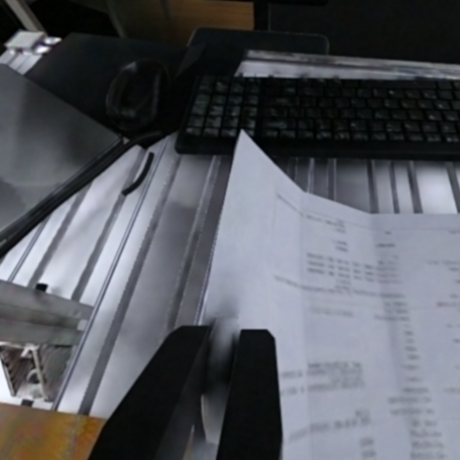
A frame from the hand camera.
What's the along-axis gap between the gripper tips and the black keyboard seen at <409, 104> (cm)? Digits only.
20.9
Give the horizontal offset in the image from the fingertips to the black keyboard seen at <409, 104>. [cm] Digits only. Positive means left.
-17.1
Is the black computer mouse seen at <151, 79> leftward or rightward of the gripper?
left
After going 32 centimeters forward, am I still short of the black computer mouse seen at <151, 79>?
no
